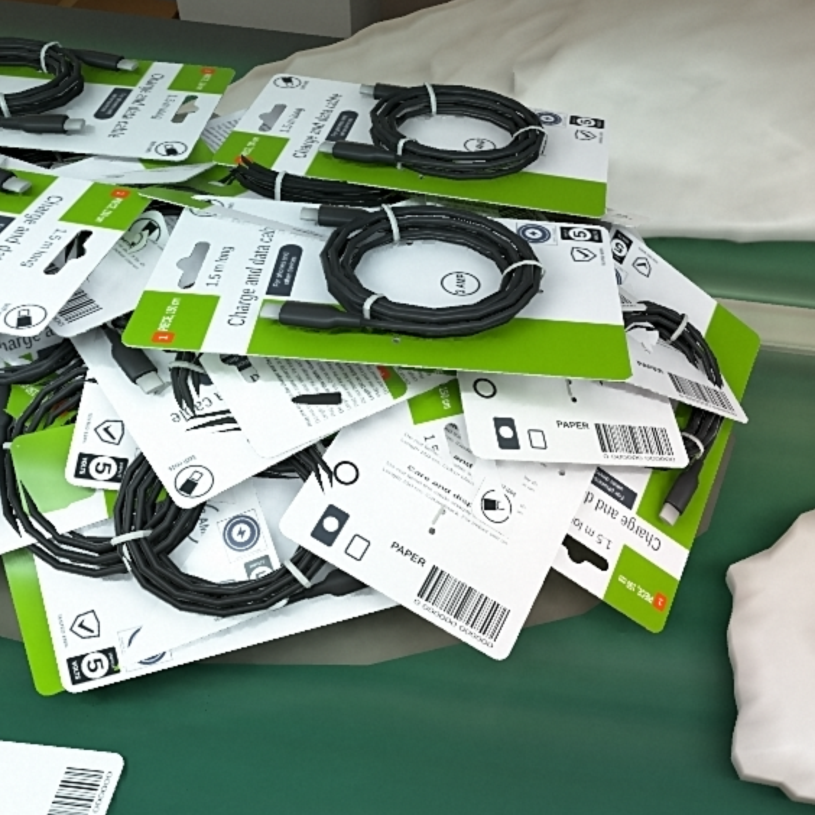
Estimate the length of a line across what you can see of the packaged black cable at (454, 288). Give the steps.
Real size ~ 18.0 cm
Edge pixels: (154, 267), (619, 300)
Apparent size = sqrt((619 - 154)**2 + (300 - 267)**2) = 466 px
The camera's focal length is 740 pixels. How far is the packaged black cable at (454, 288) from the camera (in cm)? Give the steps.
Depth = focal length * real size / apparent size = 740 * 18.0 / 466 = 28.6 cm
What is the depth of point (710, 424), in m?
0.345
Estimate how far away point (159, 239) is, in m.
0.313
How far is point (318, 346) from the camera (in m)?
0.263
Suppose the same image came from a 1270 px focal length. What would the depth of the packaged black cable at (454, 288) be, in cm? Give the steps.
Depth = focal length * real size / apparent size = 1270 * 18.0 / 466 = 49.1 cm
